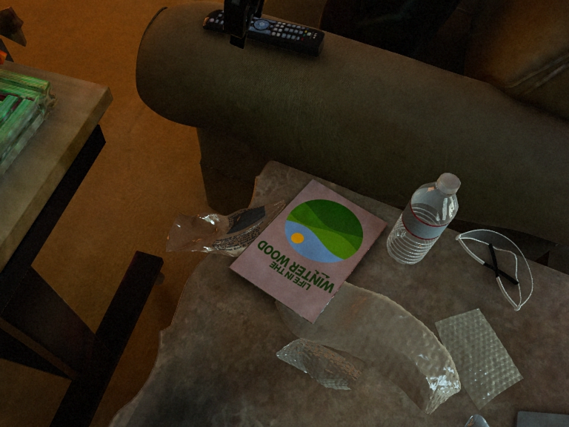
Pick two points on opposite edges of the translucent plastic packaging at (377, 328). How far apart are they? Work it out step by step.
True size ~ 9.4 cm
Edges: (360, 358), (394, 301)
Size in the image = sqrt((394 - 360)**2 + (358 - 301)**2) = 66 px
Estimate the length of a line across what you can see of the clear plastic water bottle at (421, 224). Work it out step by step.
True size ~ 6.2 cm
Edges: (402, 212), (439, 236)
Size in the image = sqrt((439 - 402)**2 + (236 - 212)**2) = 44 px
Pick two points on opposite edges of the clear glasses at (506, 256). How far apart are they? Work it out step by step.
True size ~ 5.7 cm
Edges: (491, 269), (518, 247)
Size in the image = sqrt((518 - 491)**2 + (269 - 247)**2) = 35 px
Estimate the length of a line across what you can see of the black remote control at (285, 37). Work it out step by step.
True size ~ 4.5 cm
Edges: (283, 48), (289, 23)
Size in the image = sqrt((289 - 283)**2 + (48 - 23)**2) = 26 px
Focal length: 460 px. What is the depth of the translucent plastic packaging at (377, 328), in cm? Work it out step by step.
Distance from the camera = focal length * true size / size in the image = 460 * 9.4 / 66 = 65.5 cm
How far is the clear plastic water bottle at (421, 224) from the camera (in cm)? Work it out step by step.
Distance from the camera = focal length * true size / size in the image = 460 * 6.2 / 44 = 64.8 cm
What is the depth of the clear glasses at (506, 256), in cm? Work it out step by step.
Distance from the camera = focal length * true size / size in the image = 460 * 5.7 / 35 = 74.9 cm
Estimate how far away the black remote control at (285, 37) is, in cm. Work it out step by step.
Distance from the camera = focal length * true size / size in the image = 460 * 4.5 / 26 = 79.6 cm
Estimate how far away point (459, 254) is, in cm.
76.1
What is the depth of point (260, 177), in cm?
81.0
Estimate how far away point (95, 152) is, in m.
0.709
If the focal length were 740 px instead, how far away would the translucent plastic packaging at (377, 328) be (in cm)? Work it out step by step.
Distance from the camera = focal length * true size / size in the image = 740 * 9.4 / 66 = 105.4 cm
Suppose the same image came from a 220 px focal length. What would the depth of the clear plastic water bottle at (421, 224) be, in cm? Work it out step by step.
Distance from the camera = focal length * true size / size in the image = 220 * 6.2 / 44 = 31.0 cm
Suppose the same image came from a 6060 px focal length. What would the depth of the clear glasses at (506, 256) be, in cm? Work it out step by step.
Distance from the camera = focal length * true size / size in the image = 6060 * 5.7 / 35 = 986.9 cm
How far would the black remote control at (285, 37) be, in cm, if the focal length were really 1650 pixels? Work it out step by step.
Distance from the camera = focal length * true size / size in the image = 1650 * 4.5 / 26 = 285.6 cm
